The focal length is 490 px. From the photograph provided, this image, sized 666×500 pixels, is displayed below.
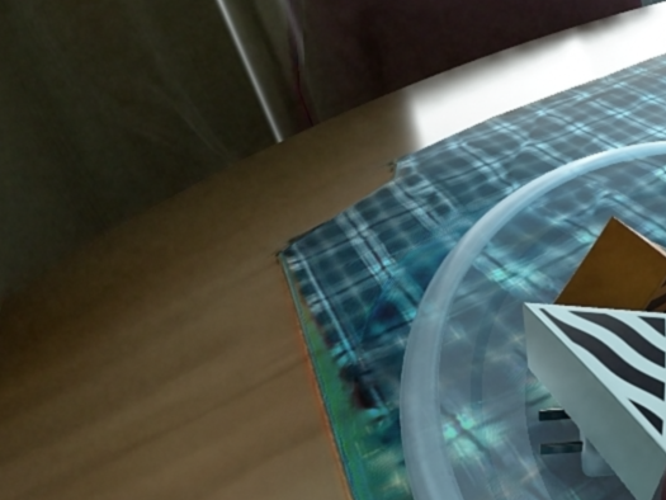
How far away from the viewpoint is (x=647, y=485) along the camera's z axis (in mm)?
86

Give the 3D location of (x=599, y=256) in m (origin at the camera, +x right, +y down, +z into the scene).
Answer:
(0.086, 0.001, 0.143)

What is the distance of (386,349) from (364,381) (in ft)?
0.057

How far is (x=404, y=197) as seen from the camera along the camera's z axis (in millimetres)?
282

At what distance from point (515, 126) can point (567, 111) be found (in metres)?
0.042

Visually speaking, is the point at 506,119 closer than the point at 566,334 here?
No

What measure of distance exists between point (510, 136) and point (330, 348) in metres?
0.192

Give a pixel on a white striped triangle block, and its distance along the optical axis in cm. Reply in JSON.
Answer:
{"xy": [614, 394], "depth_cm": 9.1}

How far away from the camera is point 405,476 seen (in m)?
0.145

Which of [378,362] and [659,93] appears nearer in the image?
[378,362]

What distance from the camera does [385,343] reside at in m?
0.198

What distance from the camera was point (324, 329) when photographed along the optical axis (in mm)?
218

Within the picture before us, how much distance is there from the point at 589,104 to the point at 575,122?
3.1 centimetres

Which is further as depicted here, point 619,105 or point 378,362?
point 619,105

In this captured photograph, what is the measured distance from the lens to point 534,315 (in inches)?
4.68

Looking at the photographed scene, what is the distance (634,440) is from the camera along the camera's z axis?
0.087 m

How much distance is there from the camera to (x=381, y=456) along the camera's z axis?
0.507ft

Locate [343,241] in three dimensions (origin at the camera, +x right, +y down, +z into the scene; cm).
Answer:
(0.6, -0.4, 26.8)
